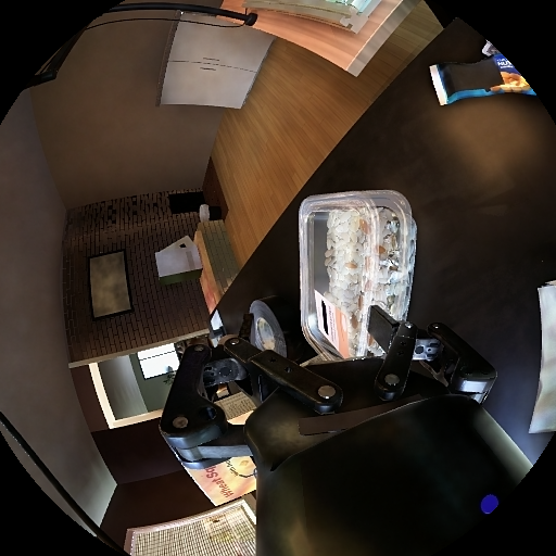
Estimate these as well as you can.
Depth to the point at (300, 400), please. Approx. 7 centimetres
The packet near (445, 97) from the point at (369, 137), distance? Approx. 11 centimetres
How far is the point at (387, 378) from me, looking through this camera? Approx. 7 centimetres
Depth to the packet near (445, 97), please. Approx. 11 centimetres
